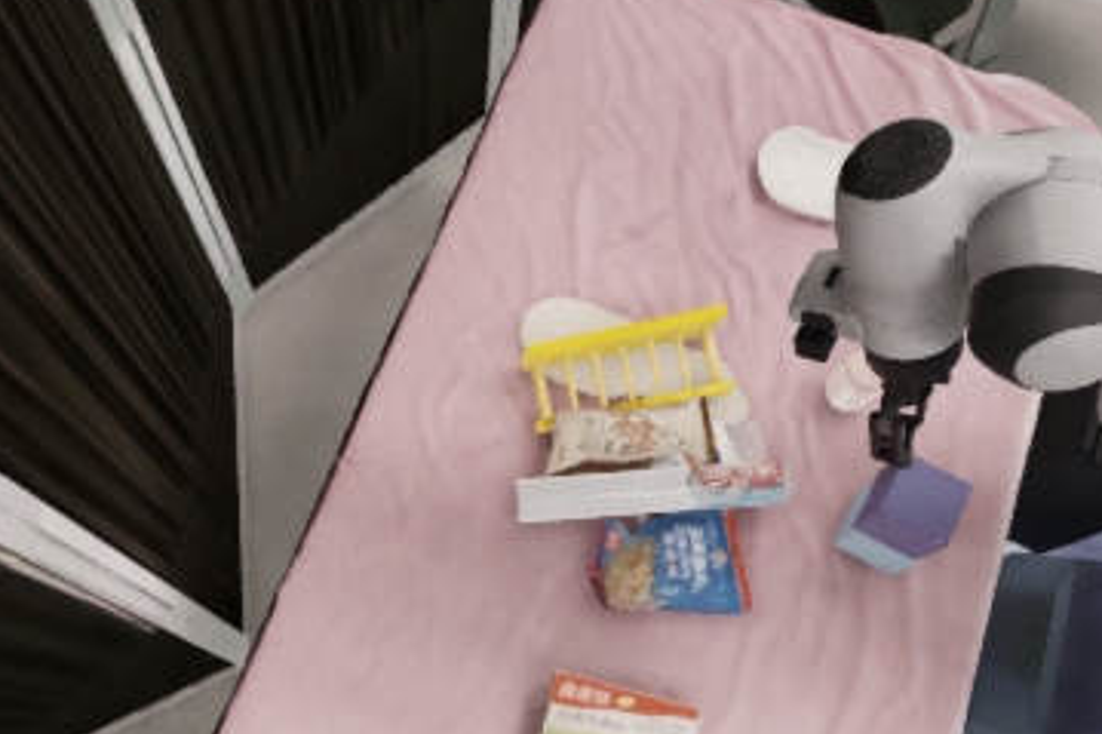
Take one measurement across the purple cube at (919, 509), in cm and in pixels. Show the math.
True size ≈ 8.8 cm
Endpoints: (871, 486), (954, 527)
Apparent size = √((954 − 871)² + (527 − 486)²) = 93 px
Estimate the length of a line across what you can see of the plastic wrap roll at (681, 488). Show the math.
True size ≈ 29.0 cm
Endpoints: (515, 502), (791, 480)
Apparent size = √((791 − 515)² + (502 − 480)²) = 277 px
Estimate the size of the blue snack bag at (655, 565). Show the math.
True size ≈ 17.6 cm
Endpoints: (586, 569), (742, 560)
Apparent size = √((742 − 586)² + (569 − 560)²) = 156 px
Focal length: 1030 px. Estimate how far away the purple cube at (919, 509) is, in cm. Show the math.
Distance = focal length × true size ÷ apparent size = 1030 × 8.8 ÷ 93 = 97.5 cm
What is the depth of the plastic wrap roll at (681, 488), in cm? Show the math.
Distance = focal length × true size ÷ apparent size = 1030 × 29.0 ÷ 277 = 107.8 cm
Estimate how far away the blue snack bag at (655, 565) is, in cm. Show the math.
Distance = focal length × true size ÷ apparent size = 1030 × 17.6 ÷ 156 = 116.2 cm
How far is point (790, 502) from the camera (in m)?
1.14
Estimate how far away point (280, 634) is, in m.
1.09
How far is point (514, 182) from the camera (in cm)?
125.4
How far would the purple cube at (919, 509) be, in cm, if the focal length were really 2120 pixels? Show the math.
Distance = focal length × true size ÷ apparent size = 2120 × 8.8 ÷ 93 = 200.6 cm
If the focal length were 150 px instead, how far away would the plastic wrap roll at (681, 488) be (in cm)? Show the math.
Distance = focal length × true size ÷ apparent size = 150 × 29.0 ÷ 277 = 15.7 cm
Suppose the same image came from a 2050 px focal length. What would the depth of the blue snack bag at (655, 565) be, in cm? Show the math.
Distance = focal length × true size ÷ apparent size = 2050 × 17.6 ÷ 156 = 231.3 cm
